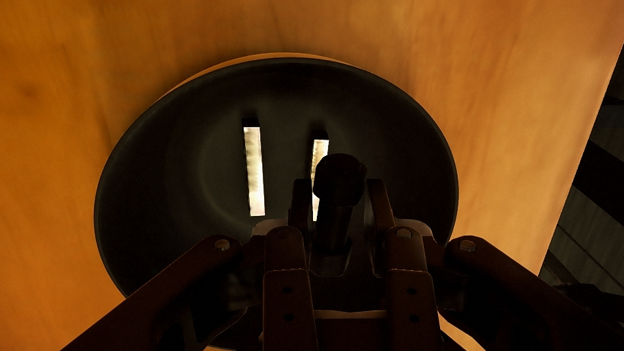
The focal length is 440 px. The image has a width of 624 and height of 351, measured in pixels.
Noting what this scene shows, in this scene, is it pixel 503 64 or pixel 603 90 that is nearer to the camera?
pixel 503 64

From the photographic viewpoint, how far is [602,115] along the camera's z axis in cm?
106.8

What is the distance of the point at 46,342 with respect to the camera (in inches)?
12.07

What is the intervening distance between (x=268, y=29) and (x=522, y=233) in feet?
0.79

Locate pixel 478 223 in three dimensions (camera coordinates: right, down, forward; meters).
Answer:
(0.121, 0.035, 0.315)

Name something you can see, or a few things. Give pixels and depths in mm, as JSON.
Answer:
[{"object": "short bar", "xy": [253, 166], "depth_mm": 243}, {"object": "black bolt", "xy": [345, 181], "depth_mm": 161}]

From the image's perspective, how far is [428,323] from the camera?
0.10 metres

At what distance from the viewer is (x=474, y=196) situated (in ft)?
0.99

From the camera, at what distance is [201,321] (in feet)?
0.44

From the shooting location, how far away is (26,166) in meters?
0.24

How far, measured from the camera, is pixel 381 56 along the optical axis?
0.24 metres

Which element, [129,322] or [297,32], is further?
[297,32]

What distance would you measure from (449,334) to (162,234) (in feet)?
0.86

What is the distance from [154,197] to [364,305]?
13.6 cm

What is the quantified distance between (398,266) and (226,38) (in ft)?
0.50

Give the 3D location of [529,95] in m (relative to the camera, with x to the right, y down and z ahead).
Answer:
(0.134, -0.049, 0.268)

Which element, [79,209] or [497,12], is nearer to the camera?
[497,12]

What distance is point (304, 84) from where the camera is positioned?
23.2cm
